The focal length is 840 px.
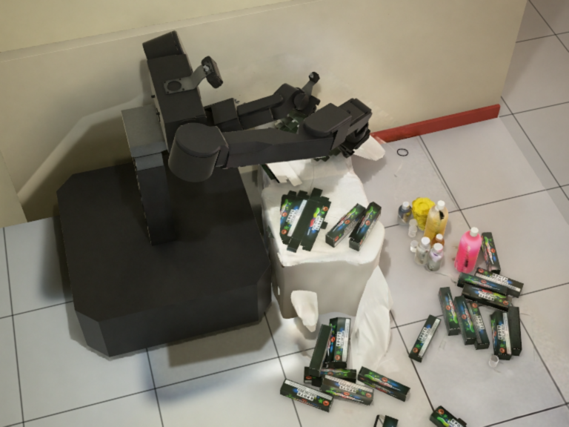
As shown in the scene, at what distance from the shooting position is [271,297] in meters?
2.756

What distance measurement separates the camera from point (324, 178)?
2747 mm

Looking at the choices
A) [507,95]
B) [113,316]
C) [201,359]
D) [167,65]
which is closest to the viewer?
[167,65]

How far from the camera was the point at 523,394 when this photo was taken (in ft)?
8.513

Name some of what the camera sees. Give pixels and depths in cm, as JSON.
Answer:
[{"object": "large pink paint bottle", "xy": [463, 265], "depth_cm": 284.4}, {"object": "flattened printed cartons", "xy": [299, 218], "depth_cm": 263.8}]

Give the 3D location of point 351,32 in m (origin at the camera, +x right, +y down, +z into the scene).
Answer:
(0.223, -0.602, 2.802)

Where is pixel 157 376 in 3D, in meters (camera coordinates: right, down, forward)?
(-0.397, 0.510, 2.631)

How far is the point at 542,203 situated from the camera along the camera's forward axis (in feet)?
10.100

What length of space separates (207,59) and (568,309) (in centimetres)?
145.5

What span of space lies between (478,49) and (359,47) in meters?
0.487

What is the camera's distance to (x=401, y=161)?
3.210 m

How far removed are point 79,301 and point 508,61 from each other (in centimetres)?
178.6

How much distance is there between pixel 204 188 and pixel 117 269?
41.1cm

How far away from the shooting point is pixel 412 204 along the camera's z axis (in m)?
2.952

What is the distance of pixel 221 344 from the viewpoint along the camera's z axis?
270.5cm

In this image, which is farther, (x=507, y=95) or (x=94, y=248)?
(x=507, y=95)

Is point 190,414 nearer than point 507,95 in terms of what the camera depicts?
Yes

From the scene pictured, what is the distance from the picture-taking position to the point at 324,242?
2.584 metres
